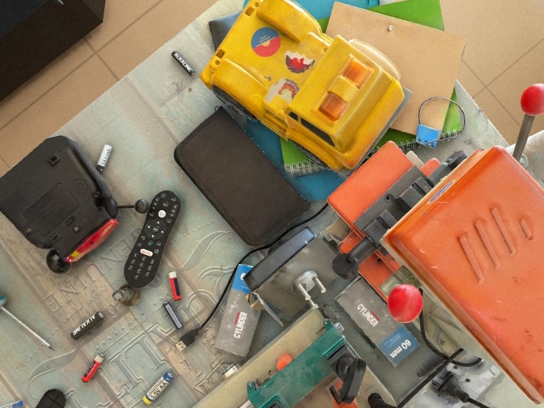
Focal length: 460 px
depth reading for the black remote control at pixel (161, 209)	0.665 m.
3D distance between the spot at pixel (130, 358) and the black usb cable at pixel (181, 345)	0.078 m.
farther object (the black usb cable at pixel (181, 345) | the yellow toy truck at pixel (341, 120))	The black usb cable.
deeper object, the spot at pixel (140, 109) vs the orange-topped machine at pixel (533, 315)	The spot at pixel (140, 109).
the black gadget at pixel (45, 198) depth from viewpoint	0.654 m.
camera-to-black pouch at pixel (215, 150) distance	0.655 m.
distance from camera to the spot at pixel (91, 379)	0.671 m.
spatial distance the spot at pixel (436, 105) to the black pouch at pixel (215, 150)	0.317 m.
